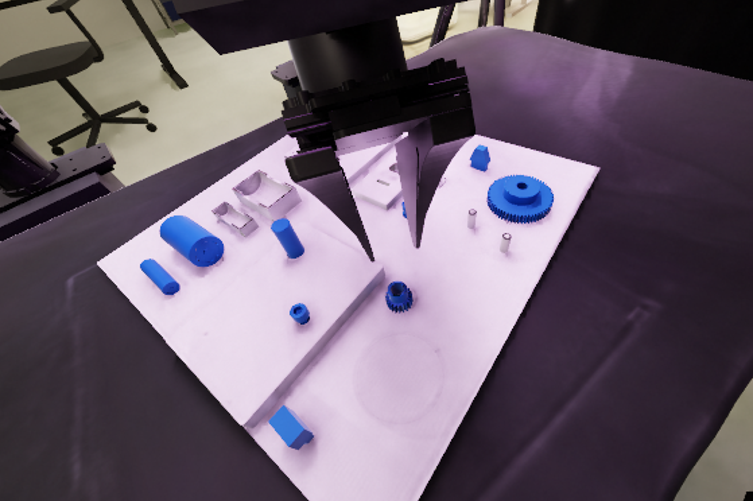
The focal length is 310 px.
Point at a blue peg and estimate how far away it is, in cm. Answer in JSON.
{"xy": [288, 244], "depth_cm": 26.9}
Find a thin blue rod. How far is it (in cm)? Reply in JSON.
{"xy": [160, 278], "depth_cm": 28.5}
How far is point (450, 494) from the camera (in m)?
0.183
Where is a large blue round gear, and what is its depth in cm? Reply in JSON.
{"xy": [516, 206], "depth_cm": 29.6}
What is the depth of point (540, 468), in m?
0.184
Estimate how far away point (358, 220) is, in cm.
18.9
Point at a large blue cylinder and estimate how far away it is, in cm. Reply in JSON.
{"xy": [178, 232], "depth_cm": 29.4}
